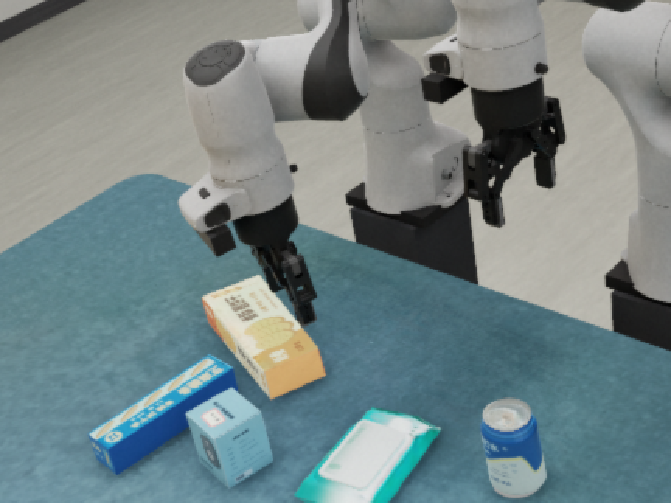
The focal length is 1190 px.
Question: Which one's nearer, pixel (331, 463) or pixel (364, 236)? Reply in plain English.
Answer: Pixel (331, 463) is in front.

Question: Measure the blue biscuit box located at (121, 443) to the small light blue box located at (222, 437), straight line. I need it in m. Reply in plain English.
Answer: The distance is about 0.16 meters.

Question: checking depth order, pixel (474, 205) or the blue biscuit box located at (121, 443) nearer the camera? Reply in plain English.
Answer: That's the blue biscuit box located at (121, 443).

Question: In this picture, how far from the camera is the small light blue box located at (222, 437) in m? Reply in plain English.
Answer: The small light blue box located at (222, 437) sits about 1.44 meters away.

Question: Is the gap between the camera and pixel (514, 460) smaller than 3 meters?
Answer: Yes

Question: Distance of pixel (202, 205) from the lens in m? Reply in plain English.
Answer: 1.32 meters.

